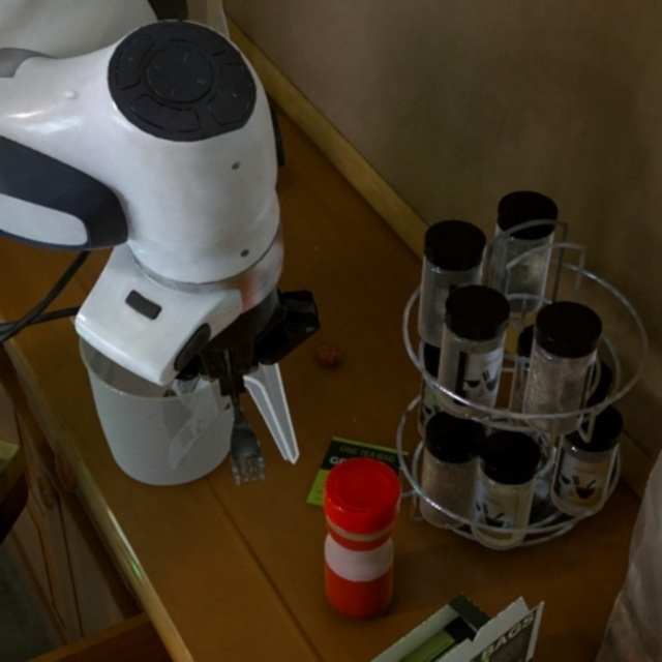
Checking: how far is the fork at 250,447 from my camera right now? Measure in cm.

94.1

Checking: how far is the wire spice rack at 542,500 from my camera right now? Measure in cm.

108.7

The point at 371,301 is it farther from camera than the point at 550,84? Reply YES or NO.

YES

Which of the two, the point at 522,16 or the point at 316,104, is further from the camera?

point at 316,104

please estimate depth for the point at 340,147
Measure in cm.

140.7

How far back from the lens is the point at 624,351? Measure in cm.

107.0

